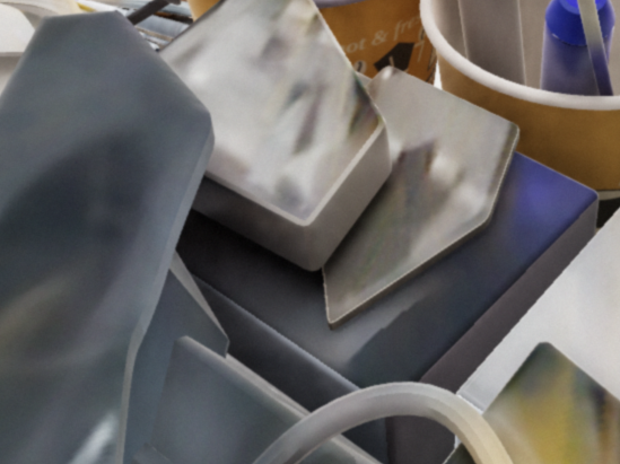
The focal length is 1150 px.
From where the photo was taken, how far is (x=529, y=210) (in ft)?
0.755

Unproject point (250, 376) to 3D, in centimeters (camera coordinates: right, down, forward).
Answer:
(-1.0, 2.5, 20.1)

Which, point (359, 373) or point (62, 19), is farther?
point (62, 19)

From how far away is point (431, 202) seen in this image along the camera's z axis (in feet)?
0.758

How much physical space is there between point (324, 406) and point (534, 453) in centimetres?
3.2

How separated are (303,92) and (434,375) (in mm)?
67

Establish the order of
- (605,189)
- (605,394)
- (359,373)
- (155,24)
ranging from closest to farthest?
(605,394) → (359,373) → (605,189) → (155,24)

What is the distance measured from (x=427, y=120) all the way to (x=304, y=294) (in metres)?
0.054

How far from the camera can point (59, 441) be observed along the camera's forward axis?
15.7 centimetres

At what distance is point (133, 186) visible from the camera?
0.195m

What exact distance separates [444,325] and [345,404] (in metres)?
0.046

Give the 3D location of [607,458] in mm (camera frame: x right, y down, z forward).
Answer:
(43, 33, 165)

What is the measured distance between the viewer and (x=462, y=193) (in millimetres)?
232

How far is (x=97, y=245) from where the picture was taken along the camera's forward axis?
0.189 metres

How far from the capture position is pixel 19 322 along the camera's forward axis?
177 millimetres

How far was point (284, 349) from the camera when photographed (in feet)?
0.705

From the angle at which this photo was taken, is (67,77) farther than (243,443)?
Yes
